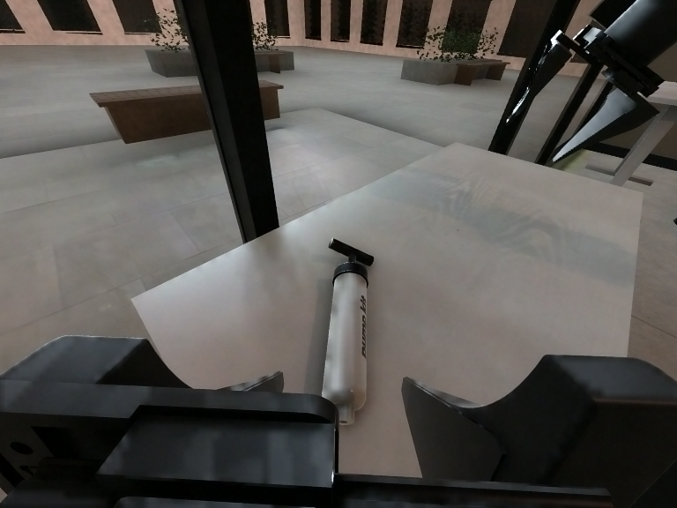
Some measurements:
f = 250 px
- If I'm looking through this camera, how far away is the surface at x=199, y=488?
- 3.1 cm
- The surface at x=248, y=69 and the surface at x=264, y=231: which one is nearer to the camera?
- the surface at x=248, y=69
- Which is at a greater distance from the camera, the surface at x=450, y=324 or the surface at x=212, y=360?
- the surface at x=450, y=324
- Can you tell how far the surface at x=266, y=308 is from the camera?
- 27.2 cm
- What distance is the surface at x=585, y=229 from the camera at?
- 40.8 cm
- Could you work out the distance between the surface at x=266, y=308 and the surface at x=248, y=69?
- 30.5 cm
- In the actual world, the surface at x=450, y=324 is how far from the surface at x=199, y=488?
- 27.3 cm
